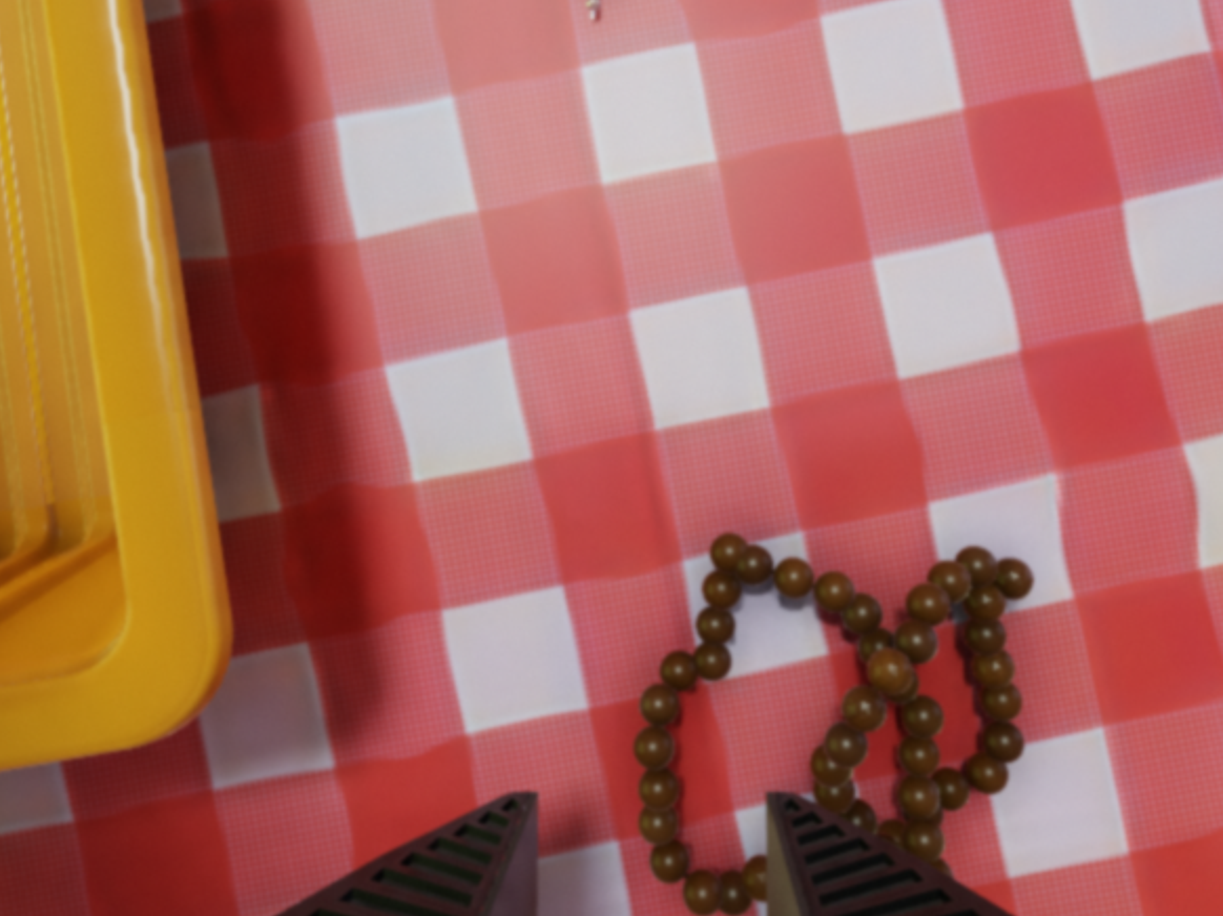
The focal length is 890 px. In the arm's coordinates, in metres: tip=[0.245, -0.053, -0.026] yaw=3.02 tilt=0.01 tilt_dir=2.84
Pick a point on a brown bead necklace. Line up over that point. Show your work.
Brown bead necklace: pixel (910, 641)
Going straight down, the gripper lands at: (655, 792)
Gap right in the image ≈ 0.046 m
Gap up in the image ≈ 0.030 m
Image right, in the arm's axes = (cos(yaw), sin(yaw)) = (cos(3.02), sin(3.02)) = (-0.993, 0.121)
Image up, in the arm's axes = (-sin(yaw), cos(yaw)) = (-0.121, -0.993)
Move = gap right × image right + gap up × image up = 0.046 × (-0.993, 0.121) + 0.030 × (-0.121, -0.993) = (-0.049, -0.024) m
Target = tip + move = (0.245, -0.053) + (-0.049, -0.024) = (0.196, -0.077) m
Length of the move = √((-0.049)² + (-0.024)²) = 0.055 m
Already lined up (within 0.02 m)? 0.055 ≥ 0.02, so no
